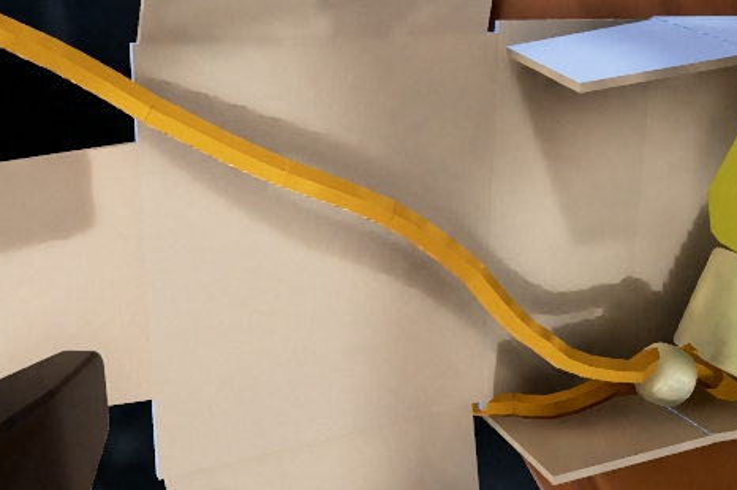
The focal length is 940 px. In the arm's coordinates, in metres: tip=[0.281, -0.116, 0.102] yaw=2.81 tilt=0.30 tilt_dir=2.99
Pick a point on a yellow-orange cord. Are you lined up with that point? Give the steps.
Yellow-orange cord: at (133, 98)
Going straight down, the gripper lands at: (347, 262)
Offset right in the image: about -0.032 m
Offset up in the image: about 0.029 m
Image right, in the arm's axes = (cos(yaw), sin(yaw)) = (cos(2.81), sin(2.81)) = (-0.946, 0.326)
Image up, in the arm's axes = (-sin(yaw), cos(yaw)) = (-0.326, -0.946)
Move = offset right * image right + offset up * image up = -0.032 * (-0.946, 0.326) + 0.029 * (-0.326, -0.946) = (0.021, -0.038) m
New position = tip + move = (0.281, -0.116) + (0.021, -0.038) = (0.302, -0.154) m
Distance to move = sqrt(0.021^2 + (-0.038)^2) = 0.043 m
Lined up (within 0.02 m)? 0.043 >= 0.02, so no
